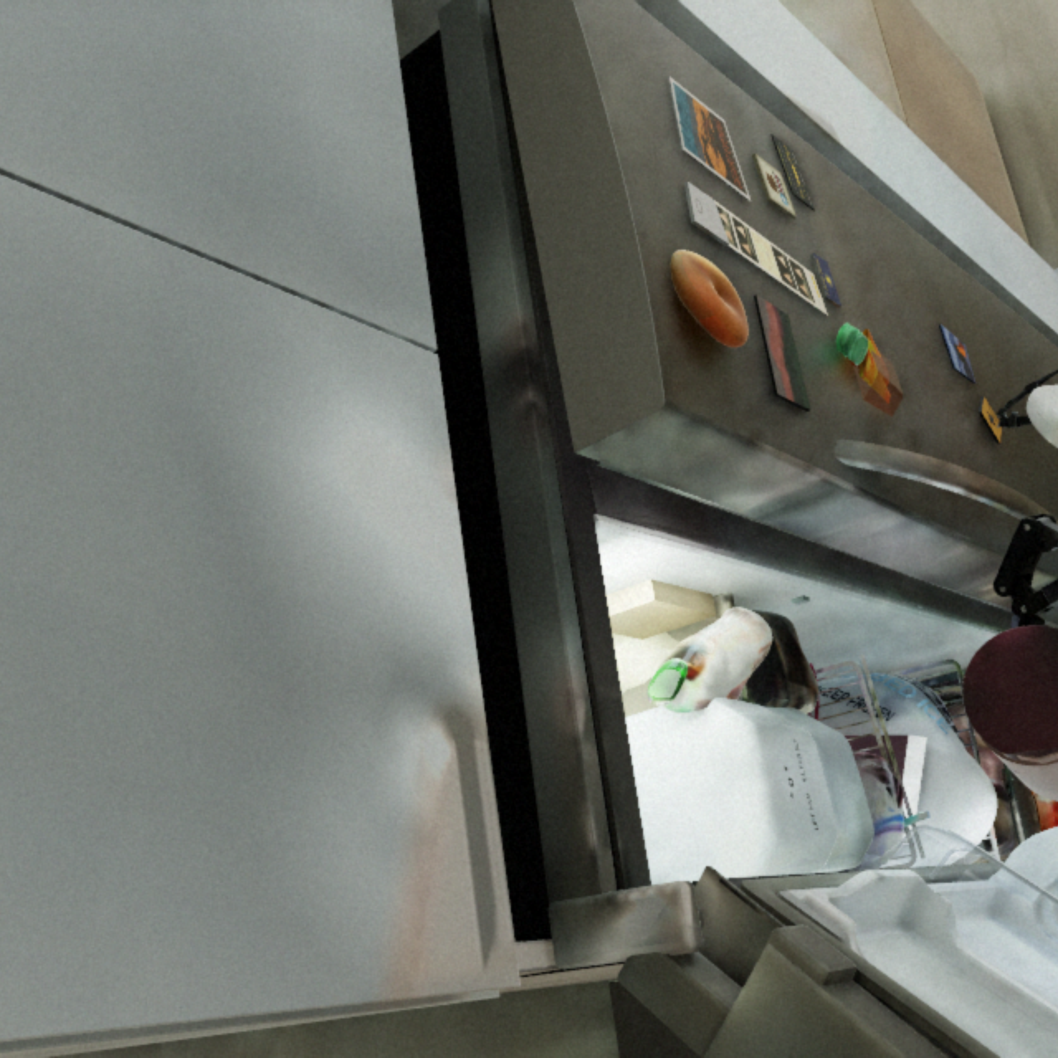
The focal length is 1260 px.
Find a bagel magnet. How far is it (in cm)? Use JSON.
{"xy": [713, 306], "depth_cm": 102.2}
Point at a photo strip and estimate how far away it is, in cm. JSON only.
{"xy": [743, 233], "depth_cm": 119.7}
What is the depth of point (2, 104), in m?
0.782
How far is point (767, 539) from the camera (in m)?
1.310
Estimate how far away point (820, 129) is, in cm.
163.4
